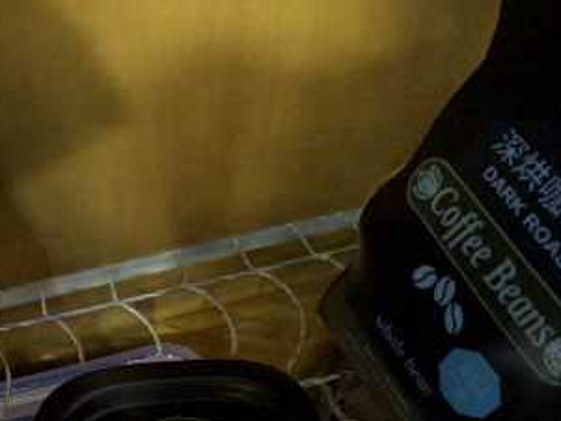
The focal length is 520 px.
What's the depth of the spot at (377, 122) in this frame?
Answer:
That's 0.290 metres.
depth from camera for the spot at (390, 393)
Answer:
0.205 metres.
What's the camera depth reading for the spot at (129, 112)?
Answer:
Roughly 0.219 metres.
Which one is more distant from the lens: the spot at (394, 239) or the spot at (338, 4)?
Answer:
The spot at (338, 4) lies farther out.
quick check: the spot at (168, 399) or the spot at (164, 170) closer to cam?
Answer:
The spot at (168, 399) is nearer.
